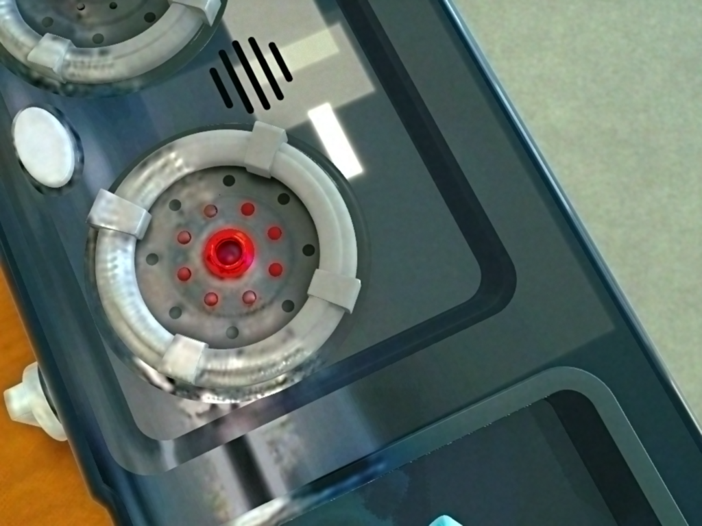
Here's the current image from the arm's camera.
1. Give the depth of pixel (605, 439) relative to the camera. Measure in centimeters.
20.0 cm
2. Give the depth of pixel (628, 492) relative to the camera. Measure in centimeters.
20.3 cm
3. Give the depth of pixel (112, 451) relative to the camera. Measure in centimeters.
19.5 cm
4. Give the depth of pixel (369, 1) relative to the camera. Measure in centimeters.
22.8 cm
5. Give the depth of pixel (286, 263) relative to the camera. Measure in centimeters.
20.7 cm
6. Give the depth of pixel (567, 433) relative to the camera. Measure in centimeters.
22.9 cm
